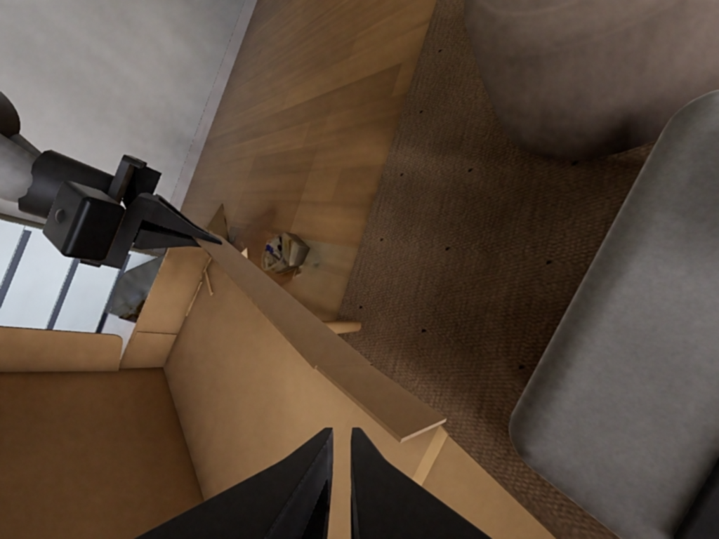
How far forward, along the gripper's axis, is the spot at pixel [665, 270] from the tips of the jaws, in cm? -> 18.1 cm.
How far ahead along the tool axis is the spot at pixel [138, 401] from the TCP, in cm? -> 21.4 cm.
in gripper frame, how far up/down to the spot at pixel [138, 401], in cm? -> 9.8 cm down.
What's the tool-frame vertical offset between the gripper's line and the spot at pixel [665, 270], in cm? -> 5.2 cm up.
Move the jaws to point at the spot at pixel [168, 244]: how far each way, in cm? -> 18.3 cm left, 7.8 cm up.
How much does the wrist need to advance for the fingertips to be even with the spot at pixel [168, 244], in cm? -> 18.0 cm.
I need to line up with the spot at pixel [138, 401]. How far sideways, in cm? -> 24.4 cm left.
